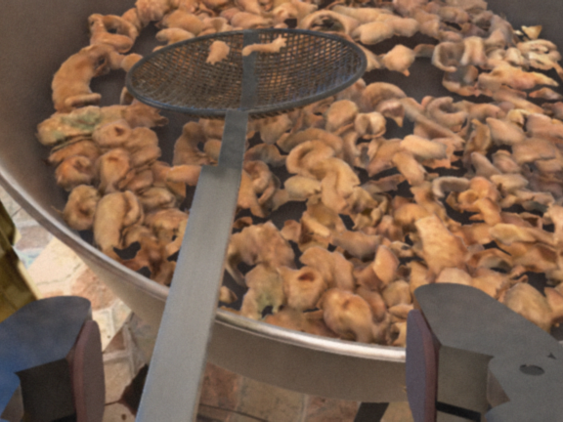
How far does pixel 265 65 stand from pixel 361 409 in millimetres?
364

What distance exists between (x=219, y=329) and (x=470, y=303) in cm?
18.1

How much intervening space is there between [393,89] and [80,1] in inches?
12.06

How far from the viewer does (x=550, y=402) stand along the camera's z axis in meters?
0.126

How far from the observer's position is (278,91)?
0.528m

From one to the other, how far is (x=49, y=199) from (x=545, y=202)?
36.3cm

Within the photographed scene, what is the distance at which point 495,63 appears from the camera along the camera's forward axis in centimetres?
59.3

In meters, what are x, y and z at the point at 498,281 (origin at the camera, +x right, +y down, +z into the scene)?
(0.145, 0.048, 0.435)

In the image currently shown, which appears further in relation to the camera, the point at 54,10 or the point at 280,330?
the point at 54,10

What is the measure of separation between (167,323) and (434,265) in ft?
0.775

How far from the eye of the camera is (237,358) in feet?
1.299

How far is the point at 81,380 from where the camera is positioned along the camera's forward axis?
0.512 ft

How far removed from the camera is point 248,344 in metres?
0.345

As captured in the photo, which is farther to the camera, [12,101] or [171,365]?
[12,101]

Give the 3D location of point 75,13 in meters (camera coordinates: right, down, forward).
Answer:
(-0.195, -0.188, 0.594)

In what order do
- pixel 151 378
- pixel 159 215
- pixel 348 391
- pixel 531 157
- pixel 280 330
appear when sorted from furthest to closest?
pixel 531 157 → pixel 159 215 → pixel 348 391 → pixel 280 330 → pixel 151 378

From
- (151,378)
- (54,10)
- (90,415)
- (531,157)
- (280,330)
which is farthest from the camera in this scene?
(54,10)

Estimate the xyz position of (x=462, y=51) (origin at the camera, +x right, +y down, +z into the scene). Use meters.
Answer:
(0.172, -0.152, 0.613)

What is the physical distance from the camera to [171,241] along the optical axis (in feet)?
1.544

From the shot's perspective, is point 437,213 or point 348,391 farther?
point 437,213

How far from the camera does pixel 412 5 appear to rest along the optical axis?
2.047ft

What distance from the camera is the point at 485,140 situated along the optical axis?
525 millimetres

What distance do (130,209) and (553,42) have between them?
0.486m
